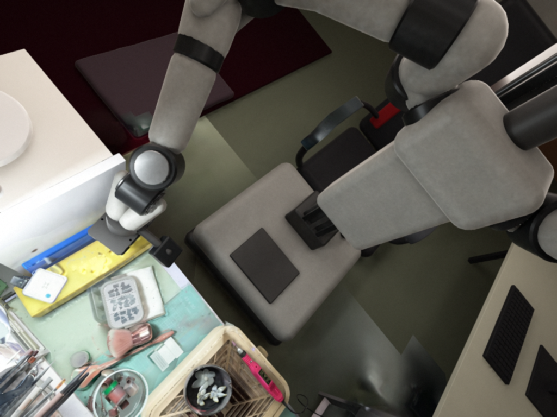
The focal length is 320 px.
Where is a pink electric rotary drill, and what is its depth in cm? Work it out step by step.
Location: (266, 381)
Edge pixels: (238, 348), (286, 406)
Size in pixels = √((286 - 238)² + (406 - 348)²) = 75 px
Actual size ≈ 15.5 cm
Depth = focal length · actual size / size in pixels = 320 · 15.5 / 75 = 66.1 cm
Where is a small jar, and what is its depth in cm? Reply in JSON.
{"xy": [113, 394], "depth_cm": 57.5}
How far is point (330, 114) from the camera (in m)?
1.203
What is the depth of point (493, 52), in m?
0.347
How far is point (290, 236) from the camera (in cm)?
110.7
